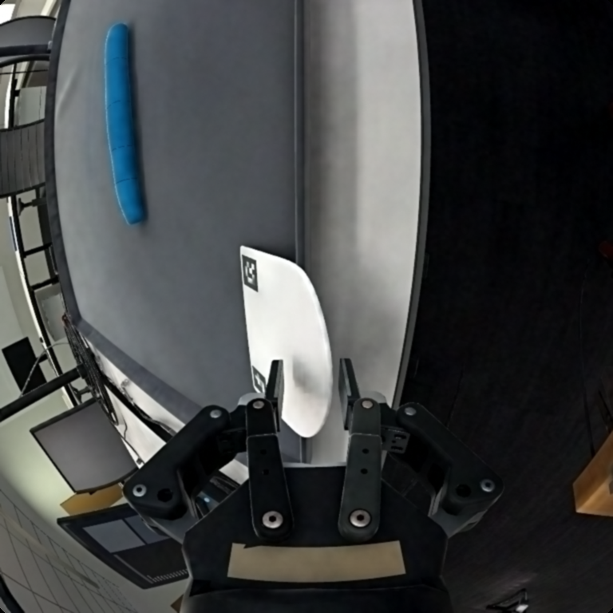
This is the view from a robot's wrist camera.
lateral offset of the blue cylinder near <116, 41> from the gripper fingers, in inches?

Should be 7.8 in left.

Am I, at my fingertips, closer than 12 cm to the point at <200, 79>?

no

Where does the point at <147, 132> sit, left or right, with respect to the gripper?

Easy: left.

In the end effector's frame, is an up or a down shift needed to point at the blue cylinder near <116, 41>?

It's up.

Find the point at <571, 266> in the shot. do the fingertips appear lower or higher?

In the shot, the fingertips appear lower than the point at <571, 266>.

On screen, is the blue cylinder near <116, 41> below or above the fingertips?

In the image, the blue cylinder near <116, 41> is above the fingertips.

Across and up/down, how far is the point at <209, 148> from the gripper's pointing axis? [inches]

The gripper should go 2.8 in left and 5.2 in up.

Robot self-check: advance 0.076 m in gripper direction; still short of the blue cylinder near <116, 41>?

yes

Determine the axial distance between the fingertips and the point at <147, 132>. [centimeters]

About 11.1 cm along the axis.

